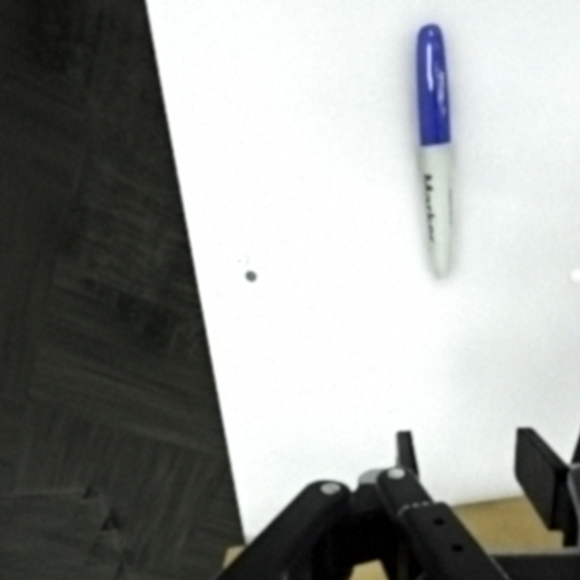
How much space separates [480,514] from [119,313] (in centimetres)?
90.4

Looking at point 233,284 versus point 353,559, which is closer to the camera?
point 353,559

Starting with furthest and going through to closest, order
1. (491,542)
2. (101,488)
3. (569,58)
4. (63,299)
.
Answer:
(101,488) > (63,299) > (491,542) > (569,58)

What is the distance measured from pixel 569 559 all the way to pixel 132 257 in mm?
1002

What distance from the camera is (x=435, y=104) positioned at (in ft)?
0.747

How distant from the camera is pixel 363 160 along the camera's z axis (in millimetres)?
260

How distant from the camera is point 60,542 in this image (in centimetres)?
130.2

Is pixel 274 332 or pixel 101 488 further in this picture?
pixel 101 488

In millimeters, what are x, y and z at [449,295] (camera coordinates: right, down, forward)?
(112, 5, 278)

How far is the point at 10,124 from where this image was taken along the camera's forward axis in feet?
3.091

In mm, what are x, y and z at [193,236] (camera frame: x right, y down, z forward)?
(-53, -28, 286)

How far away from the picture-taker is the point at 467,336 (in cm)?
28.5

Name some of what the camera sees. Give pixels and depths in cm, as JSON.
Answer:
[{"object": "marker", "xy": [439, 188], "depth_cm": 24.3}]

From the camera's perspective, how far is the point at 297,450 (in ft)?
1.087

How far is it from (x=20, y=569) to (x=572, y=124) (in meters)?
1.757

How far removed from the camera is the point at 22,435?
3.865 ft

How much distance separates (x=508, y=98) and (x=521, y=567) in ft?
0.819

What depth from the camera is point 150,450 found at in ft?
3.810
